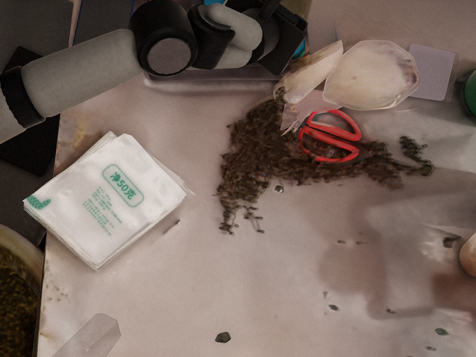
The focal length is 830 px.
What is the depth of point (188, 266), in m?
1.11
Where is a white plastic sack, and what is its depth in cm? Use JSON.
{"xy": [394, 70], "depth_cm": 116.9}
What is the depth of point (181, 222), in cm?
113.2
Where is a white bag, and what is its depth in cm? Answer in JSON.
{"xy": [87, 206], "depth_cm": 107.8}
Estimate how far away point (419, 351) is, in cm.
111.1
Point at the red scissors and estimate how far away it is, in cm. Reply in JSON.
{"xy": [312, 132], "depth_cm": 117.9}
